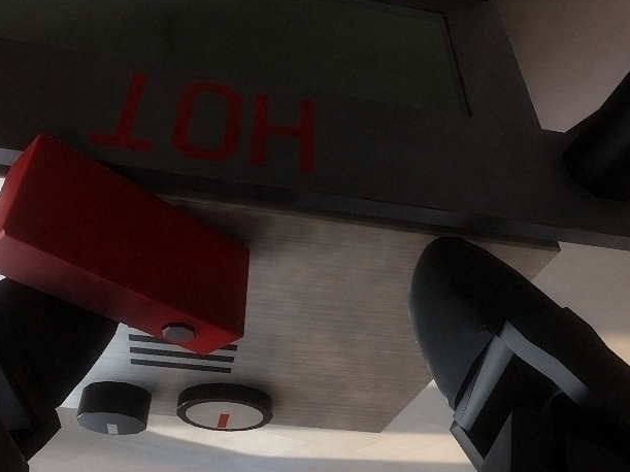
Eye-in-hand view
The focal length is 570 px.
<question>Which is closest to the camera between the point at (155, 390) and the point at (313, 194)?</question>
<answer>the point at (313, 194)</answer>
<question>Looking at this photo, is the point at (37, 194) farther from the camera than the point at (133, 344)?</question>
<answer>no</answer>
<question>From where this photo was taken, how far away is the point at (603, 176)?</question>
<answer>4.9 inches</answer>
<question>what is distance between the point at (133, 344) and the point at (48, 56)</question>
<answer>3.2 inches</answer>
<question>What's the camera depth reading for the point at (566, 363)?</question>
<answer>3.2 inches</answer>
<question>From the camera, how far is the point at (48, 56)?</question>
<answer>4.5 inches</answer>
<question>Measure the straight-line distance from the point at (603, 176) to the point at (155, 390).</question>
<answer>5.7 inches</answer>
